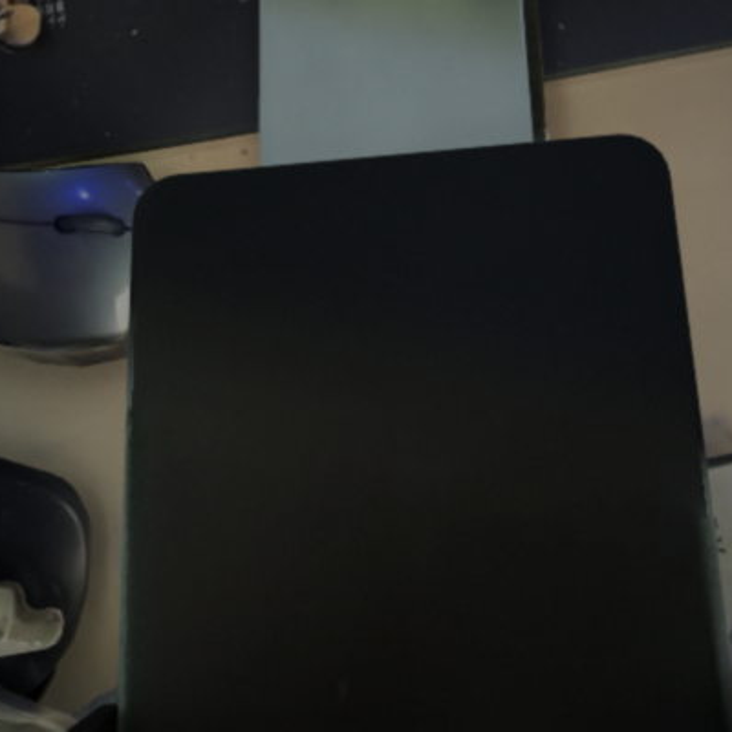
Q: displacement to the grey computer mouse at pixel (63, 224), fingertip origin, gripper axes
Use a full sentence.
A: From the current fingertip position, the grey computer mouse at pixel (63, 224) is reached by moving 8.8 centimeters left, 4.8 centimeters up and 11.5 centimeters forward.
